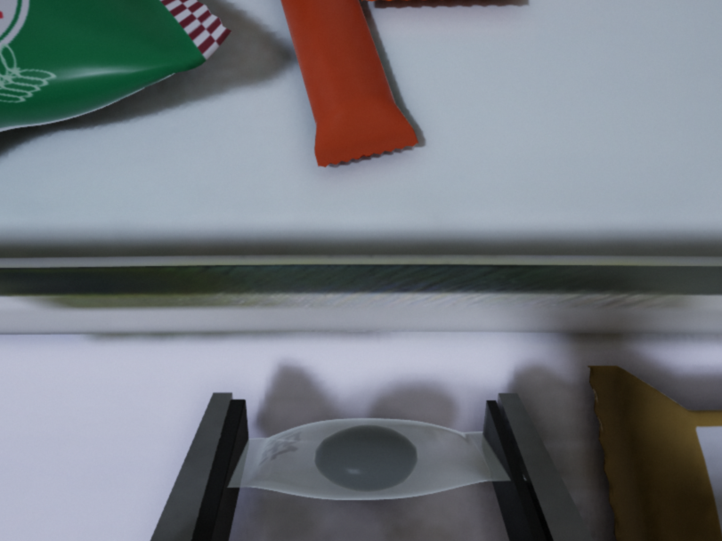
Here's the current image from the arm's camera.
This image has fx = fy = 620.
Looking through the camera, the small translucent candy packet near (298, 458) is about 11 centimetres away.
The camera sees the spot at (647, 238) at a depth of 17 centimetres.
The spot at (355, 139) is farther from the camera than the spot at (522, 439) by 6 centimetres.
